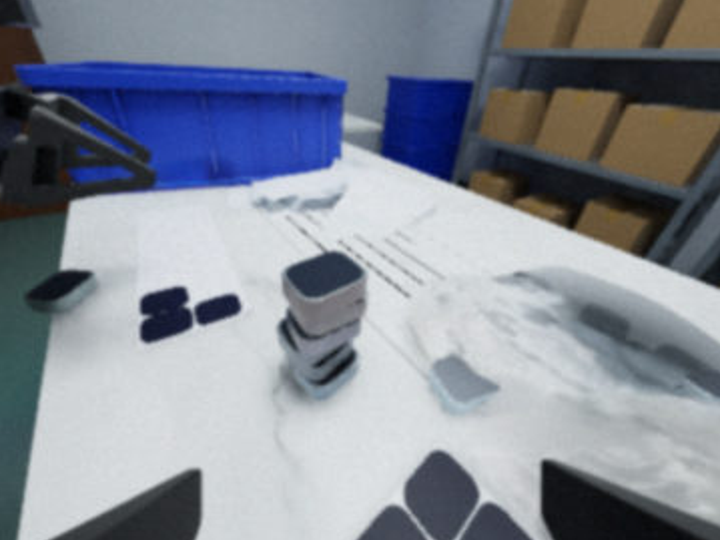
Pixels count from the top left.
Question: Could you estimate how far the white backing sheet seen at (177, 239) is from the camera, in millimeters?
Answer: 477 mm

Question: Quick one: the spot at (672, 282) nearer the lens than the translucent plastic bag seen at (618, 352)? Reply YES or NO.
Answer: NO

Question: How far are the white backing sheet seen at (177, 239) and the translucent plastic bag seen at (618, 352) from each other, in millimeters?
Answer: 599 mm

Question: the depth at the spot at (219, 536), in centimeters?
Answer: 21.2 cm

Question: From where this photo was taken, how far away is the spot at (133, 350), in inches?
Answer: 12.3 in

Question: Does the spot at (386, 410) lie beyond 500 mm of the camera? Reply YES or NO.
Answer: NO

